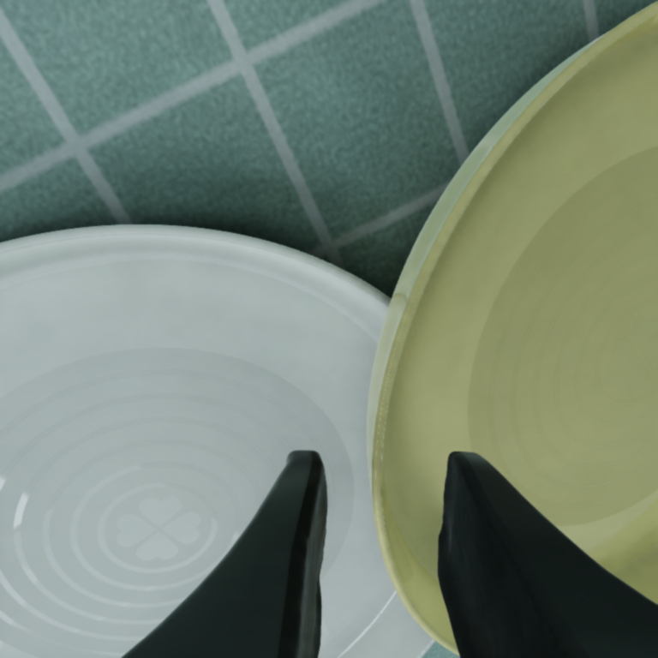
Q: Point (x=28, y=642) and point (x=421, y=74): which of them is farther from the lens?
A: Point (x=28, y=642).
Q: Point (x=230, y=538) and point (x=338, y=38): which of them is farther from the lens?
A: Point (x=230, y=538).
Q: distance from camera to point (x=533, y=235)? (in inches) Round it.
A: 6 inches.
